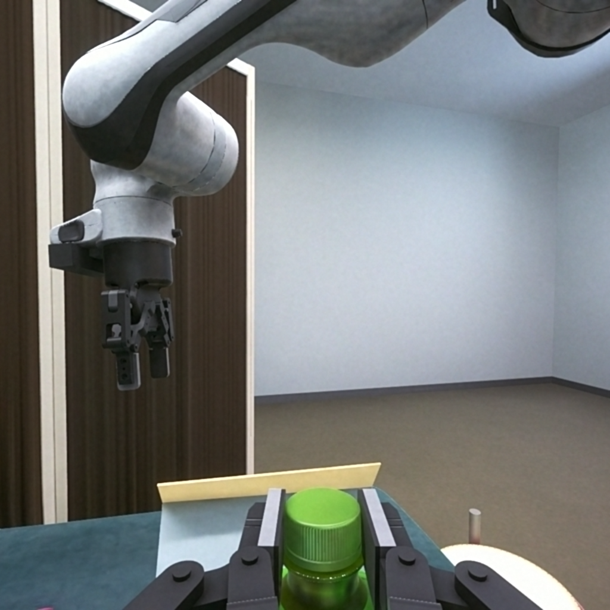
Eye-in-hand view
- Taking depth into account, what's the distance between the point at (x=190, y=465) and the long thin cylinder at (x=473, y=526)? (Unit: m) A rough figure will do. Just the number.
= 0.71
- Which of the long thin cylinder at (x=473, y=526) or the point at (x=327, y=531) is the shorter distance from the camera?
= point at (x=327, y=531)
- Verify: the point at (x=70, y=89) has smaller depth from the camera than the point at (x=158, y=222). Yes or no?
= Yes.
- If I'm looking through this camera, how far away is the point at (x=75, y=422)? (Unit: m) A rough figure will do. Just the number.
= 0.83
